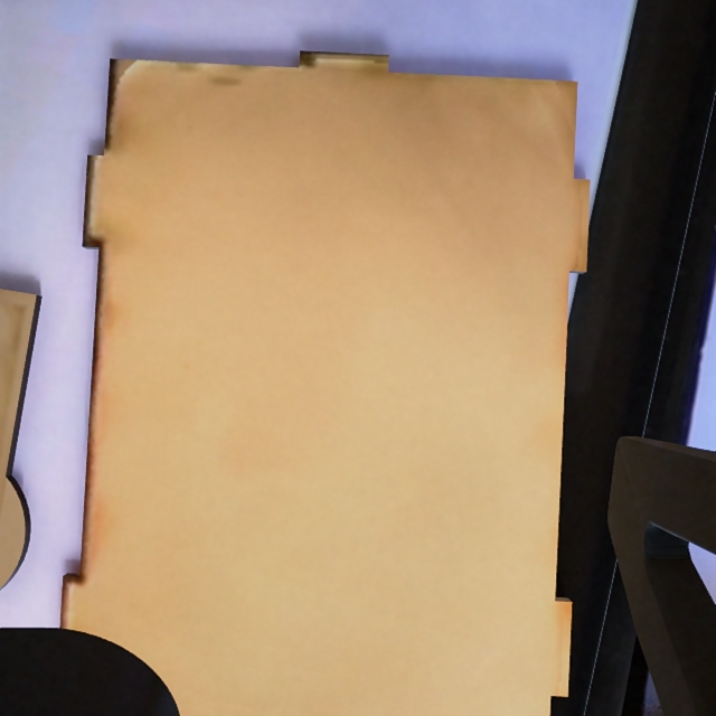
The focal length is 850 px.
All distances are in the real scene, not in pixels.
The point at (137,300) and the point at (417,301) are 1.9 inches apart.
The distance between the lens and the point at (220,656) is 5.6 inches.
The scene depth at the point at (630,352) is 5.8 inches.
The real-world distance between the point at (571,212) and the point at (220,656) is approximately 3.8 inches.
